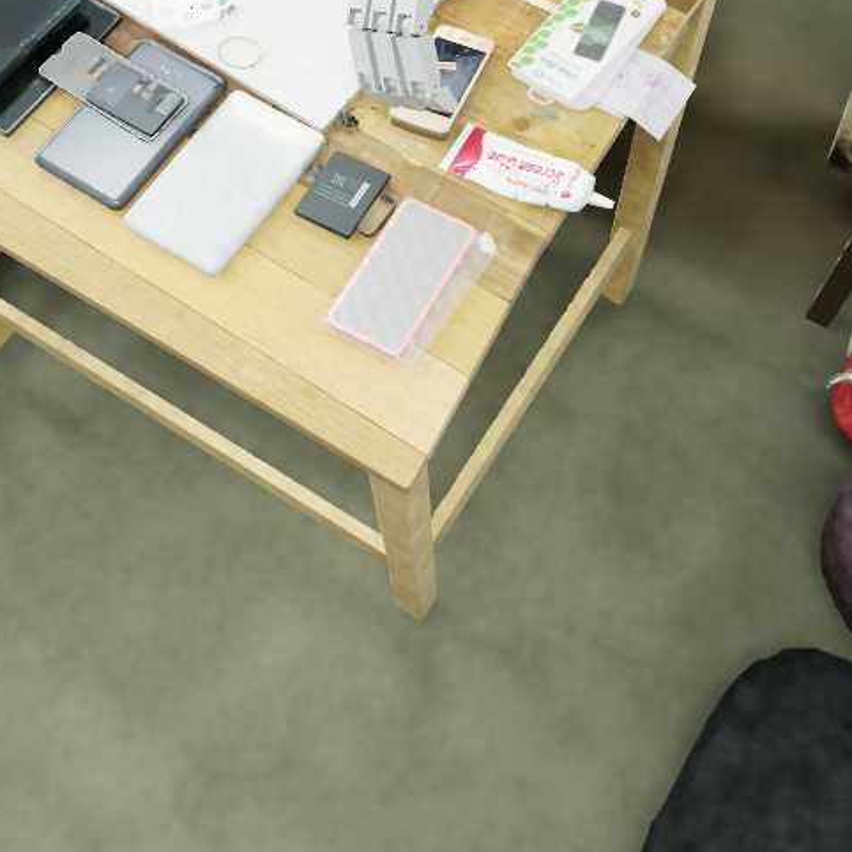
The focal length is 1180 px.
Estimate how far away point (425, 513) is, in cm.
133.7
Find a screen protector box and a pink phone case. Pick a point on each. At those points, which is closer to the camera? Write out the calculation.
Screen protector box: pixel (608, 11), depth ≈ 125.4 cm
Pink phone case: pixel (409, 266), depth ≈ 113.5 cm
Compare the depths: 113.5 < 125.4
Closer: pink phone case
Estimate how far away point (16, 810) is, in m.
1.666
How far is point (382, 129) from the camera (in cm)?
121.8
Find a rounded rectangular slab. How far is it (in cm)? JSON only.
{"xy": [75, 159], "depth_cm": 121.1}
